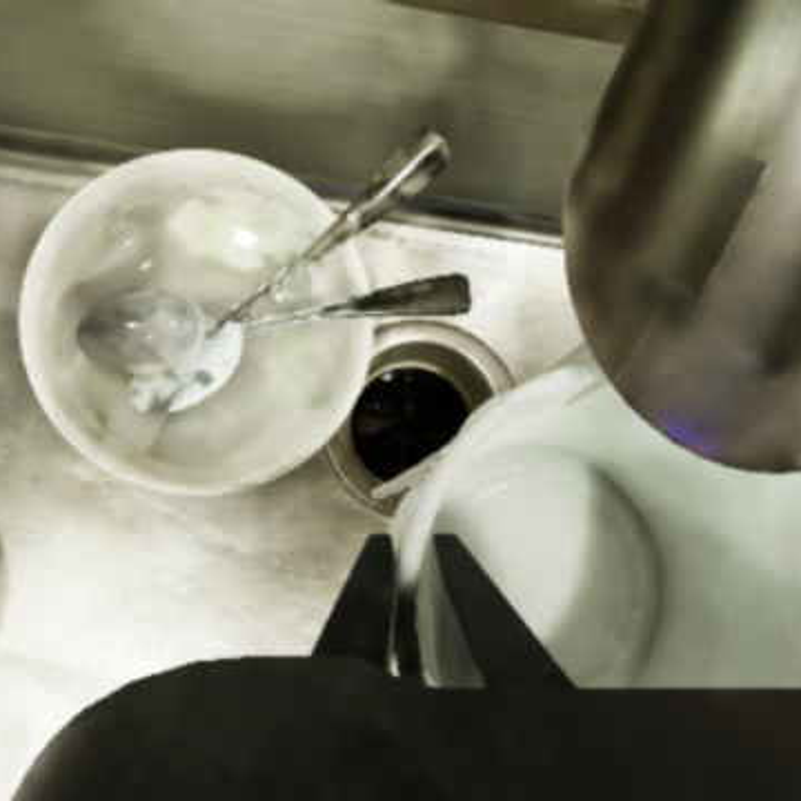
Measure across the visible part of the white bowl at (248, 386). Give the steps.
Real size ≈ 16.7 cm
Edge pixels: (20, 322), (373, 322)
Size in the image = 373 − 20 = 353 px
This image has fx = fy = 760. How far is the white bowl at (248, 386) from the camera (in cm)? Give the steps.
Distance from the camera = focal length × real size / size in the image = 760 × 16.7 / 353 = 36.0 cm
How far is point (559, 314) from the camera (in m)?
0.44
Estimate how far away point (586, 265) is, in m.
0.09
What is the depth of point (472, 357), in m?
0.44
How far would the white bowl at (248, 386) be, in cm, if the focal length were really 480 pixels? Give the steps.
Distance from the camera = focal length × real size / size in the image = 480 × 16.7 / 353 = 22.7 cm
